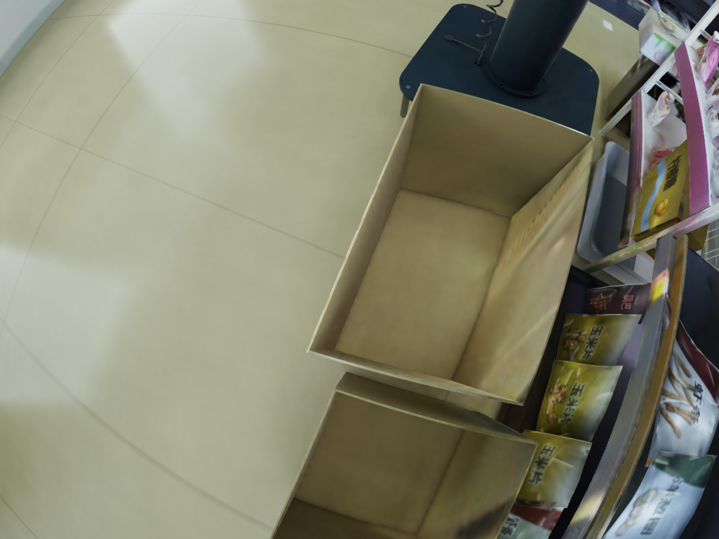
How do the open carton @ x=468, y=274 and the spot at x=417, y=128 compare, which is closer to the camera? The spot at x=417, y=128.
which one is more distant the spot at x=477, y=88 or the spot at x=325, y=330 The spot at x=477, y=88.
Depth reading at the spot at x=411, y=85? 81cm.
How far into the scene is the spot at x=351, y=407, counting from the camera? 87cm.
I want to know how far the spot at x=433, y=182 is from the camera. 92cm.
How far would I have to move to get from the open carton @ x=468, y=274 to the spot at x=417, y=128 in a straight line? 43cm.
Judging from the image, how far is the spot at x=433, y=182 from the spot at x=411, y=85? 27cm.
